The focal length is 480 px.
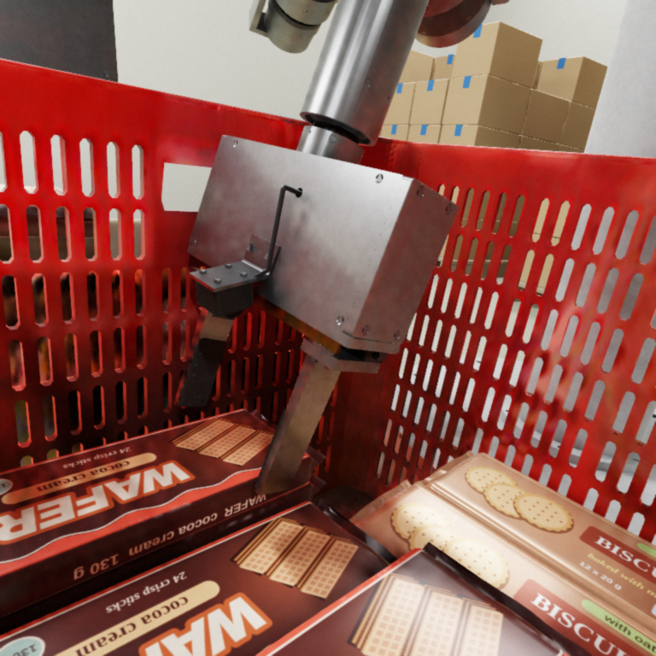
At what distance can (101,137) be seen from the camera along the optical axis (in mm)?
293

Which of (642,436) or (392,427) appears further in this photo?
(642,436)

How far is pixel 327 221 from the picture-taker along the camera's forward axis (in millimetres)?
243

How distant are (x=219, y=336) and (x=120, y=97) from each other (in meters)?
0.162

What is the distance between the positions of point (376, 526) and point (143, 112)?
1.018ft

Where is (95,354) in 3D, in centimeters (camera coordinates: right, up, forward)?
(-18.0, -2.1, 36.9)

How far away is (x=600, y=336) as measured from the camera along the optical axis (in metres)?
0.349

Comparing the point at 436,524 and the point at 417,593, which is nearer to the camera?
the point at 417,593

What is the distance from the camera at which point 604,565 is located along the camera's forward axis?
12.08 inches

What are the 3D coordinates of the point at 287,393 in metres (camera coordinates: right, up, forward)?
(-0.039, -0.063, 0.463)

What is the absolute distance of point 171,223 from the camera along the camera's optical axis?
336mm

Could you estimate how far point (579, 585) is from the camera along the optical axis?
0.962 ft

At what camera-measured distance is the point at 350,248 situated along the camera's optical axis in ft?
0.756

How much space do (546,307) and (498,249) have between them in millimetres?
63

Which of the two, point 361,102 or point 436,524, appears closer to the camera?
point 361,102

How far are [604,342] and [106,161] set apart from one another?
0.361m

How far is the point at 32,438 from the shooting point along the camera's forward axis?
1.031ft

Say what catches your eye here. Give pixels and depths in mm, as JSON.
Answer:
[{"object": "red plastic crate", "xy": [358, 416], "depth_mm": 529}, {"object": "biscuit pack", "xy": [600, 559], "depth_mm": 312}]
